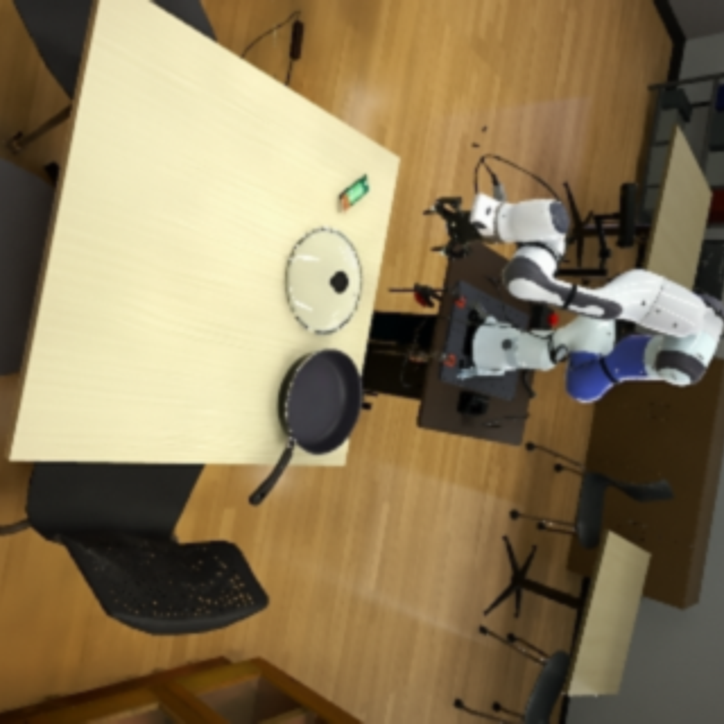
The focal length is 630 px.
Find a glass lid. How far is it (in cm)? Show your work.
Position in the image: (313, 297)
Endpoints: (323, 229), (323, 334)
Span in pixels = 334 − 229 = 105 px
Actual span ≈ 27.1 cm
Distance from the camera = focal length × actual span / span in pixels = 630 × 27.1 / 105 = 162.6 cm
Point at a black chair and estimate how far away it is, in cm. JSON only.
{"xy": [66, 507], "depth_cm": 152.7}
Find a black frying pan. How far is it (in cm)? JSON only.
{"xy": [317, 408], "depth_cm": 169.9}
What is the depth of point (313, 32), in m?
2.474
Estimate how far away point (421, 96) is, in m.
3.023
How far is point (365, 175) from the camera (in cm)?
171.0
